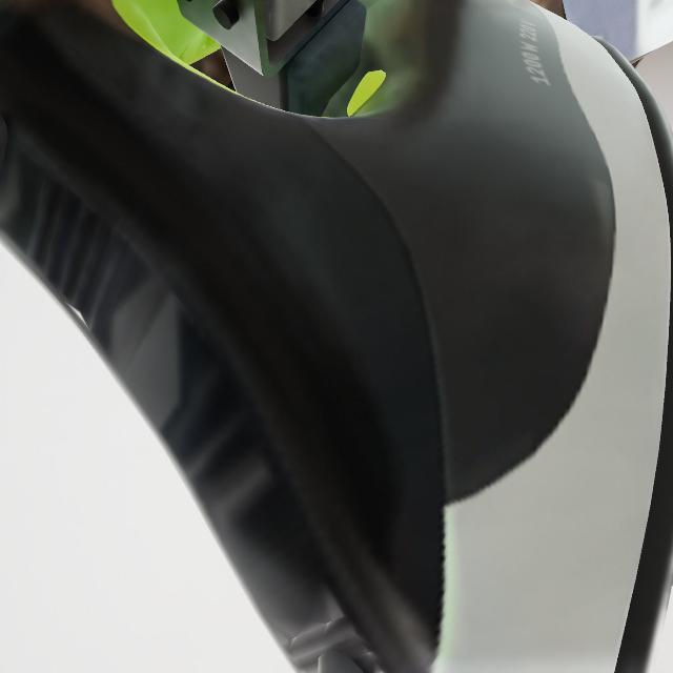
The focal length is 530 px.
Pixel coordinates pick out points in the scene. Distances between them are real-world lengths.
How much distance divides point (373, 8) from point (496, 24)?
0.047 metres

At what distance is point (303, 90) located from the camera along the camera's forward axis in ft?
0.342

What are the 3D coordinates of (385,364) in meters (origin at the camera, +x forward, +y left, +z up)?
(0.066, -0.006, -0.003)

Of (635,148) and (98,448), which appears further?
(98,448)

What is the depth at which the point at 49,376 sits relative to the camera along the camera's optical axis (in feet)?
0.907

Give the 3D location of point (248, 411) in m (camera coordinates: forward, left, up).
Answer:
(0.065, 0.011, -0.009)

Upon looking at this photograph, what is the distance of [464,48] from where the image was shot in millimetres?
103

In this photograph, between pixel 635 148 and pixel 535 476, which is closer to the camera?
pixel 535 476

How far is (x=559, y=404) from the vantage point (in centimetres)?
6.8

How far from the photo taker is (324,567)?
6.0cm

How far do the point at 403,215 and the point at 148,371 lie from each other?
43mm

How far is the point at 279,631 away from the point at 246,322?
1.58 inches

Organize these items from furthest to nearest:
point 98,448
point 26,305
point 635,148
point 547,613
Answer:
point 26,305 > point 98,448 > point 635,148 > point 547,613

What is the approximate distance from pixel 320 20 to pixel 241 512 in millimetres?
86

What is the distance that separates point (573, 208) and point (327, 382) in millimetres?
47

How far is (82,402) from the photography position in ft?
0.899

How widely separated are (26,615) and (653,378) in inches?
9.46

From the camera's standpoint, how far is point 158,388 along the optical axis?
0.078 m

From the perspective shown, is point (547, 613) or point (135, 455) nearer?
point (547, 613)

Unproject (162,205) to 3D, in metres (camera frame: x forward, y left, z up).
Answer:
(0.068, 0.022, 0.017)

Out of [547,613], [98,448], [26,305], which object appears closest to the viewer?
[547,613]

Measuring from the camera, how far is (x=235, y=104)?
0.276 ft

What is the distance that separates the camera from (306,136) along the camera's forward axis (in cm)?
8.3
